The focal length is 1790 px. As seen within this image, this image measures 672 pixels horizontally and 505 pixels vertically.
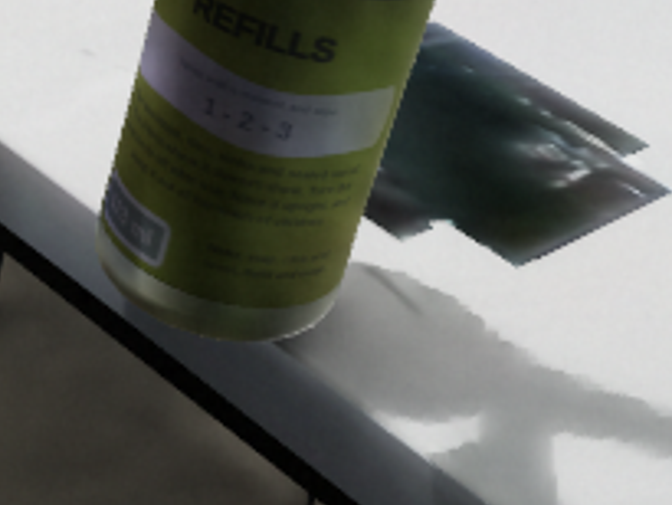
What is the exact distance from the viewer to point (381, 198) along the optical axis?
1.865 feet

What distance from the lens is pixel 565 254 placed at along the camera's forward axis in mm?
572

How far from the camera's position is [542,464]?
1.546 ft

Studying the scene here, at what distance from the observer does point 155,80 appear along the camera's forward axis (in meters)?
0.449

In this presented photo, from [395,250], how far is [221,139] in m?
0.115

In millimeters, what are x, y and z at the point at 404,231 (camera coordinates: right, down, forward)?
(21, -7, 555)

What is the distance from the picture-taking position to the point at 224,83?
17.11 inches

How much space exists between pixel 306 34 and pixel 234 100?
0.084 ft

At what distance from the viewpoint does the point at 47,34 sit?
0.601 m

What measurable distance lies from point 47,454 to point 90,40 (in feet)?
3.450

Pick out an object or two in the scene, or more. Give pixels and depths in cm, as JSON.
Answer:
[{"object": "spray bottle", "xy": [313, 80], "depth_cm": 43.2}]

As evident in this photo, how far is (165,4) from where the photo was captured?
1.453 ft

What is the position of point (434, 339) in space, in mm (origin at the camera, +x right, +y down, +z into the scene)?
(28, 24, 507)

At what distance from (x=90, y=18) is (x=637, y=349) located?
0.225 m

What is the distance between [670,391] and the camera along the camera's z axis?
0.519 m
